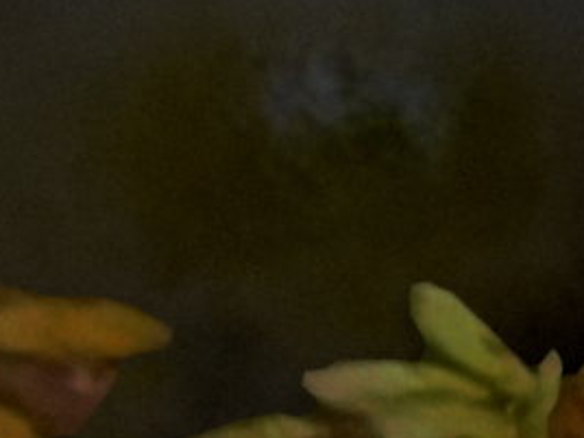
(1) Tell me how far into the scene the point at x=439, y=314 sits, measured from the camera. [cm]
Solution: 13.6 centimeters
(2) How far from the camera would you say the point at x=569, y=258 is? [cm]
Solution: 14.5 centimeters
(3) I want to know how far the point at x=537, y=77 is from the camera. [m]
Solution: 0.139 meters
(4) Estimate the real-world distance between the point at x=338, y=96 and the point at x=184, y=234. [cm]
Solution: 5.5 centimeters
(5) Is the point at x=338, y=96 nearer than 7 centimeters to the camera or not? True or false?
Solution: False
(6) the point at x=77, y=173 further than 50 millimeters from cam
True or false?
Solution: True
